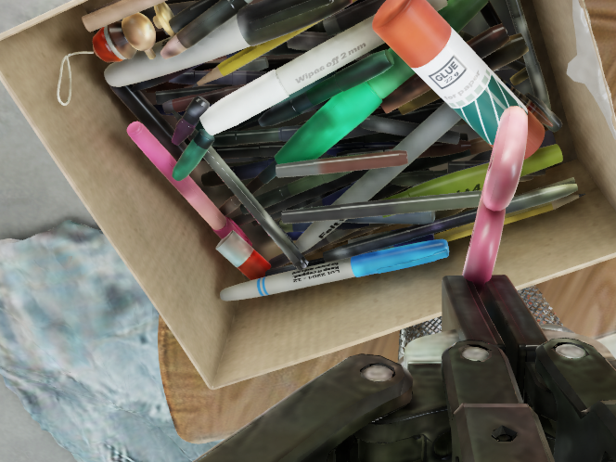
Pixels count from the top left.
1. What is the separation between the fingertips and the pen @ (180, 44)? In inches, please.
roughly 8.1 inches
2. Give the straight-line distance between the white marker @ (331, 57) and the tool tip. In inches, please.
roughly 7.4 inches
3. In camera terms, does the TCP go up or down to point at the green pen @ (343, 81)?
up
4. In the left-right direction, how far is the green pen @ (343, 81) from the fingers? In inches, please.
left 1.2 inches
